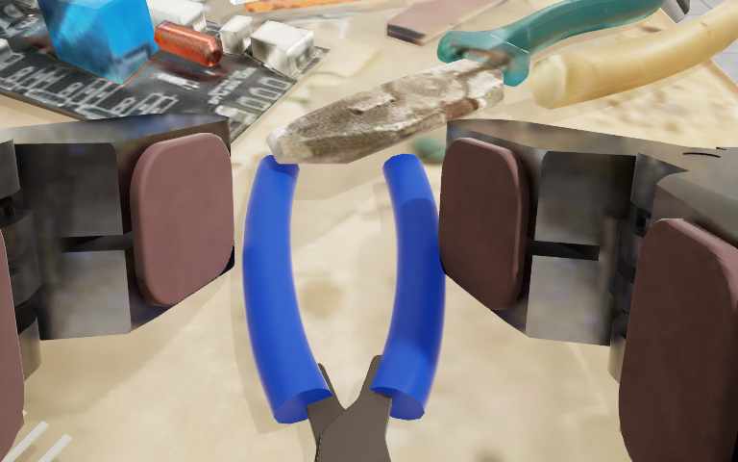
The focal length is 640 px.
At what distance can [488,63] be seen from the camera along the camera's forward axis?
205 mm

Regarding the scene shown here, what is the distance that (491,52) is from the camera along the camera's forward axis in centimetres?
20.6

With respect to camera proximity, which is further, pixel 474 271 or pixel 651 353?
pixel 474 271

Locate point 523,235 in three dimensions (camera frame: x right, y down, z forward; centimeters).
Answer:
(2.6, 0.1, 10.9)

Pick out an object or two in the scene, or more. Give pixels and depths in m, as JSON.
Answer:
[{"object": "blue handled side cutters", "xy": [422, 277], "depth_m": 0.138}]

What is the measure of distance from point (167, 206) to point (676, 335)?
83mm

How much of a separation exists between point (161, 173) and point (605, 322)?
80 mm

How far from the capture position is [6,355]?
0.244ft

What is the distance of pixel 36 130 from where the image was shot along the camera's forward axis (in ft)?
0.368

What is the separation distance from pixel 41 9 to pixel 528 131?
17.0 centimetres

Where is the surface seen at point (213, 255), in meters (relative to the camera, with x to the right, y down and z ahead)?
(-0.031, 0.005, 0.130)

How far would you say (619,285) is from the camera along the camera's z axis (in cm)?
10.0

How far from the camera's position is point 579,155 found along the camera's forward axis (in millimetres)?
102

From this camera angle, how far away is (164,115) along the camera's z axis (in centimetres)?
14.0

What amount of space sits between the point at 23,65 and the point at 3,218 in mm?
145

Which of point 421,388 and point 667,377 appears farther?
point 421,388

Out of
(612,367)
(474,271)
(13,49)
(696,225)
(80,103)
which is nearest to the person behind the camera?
(696,225)

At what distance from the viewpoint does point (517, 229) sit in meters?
0.108
